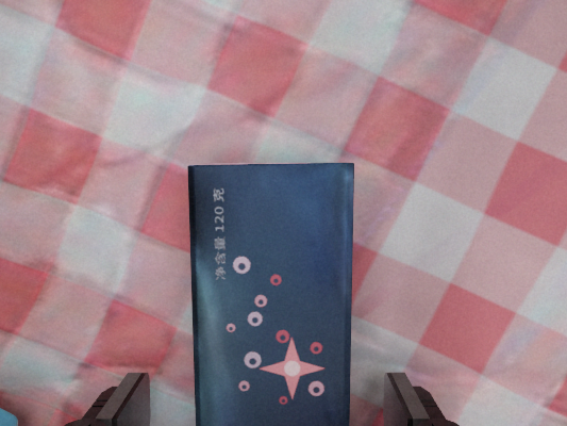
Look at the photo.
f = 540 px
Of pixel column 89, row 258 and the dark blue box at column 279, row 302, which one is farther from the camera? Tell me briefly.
Pixel column 89, row 258 is deeper.
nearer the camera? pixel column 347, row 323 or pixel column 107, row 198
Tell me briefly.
Pixel column 347, row 323 is closest.
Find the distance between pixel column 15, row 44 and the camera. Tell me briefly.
Close to 202 mm.
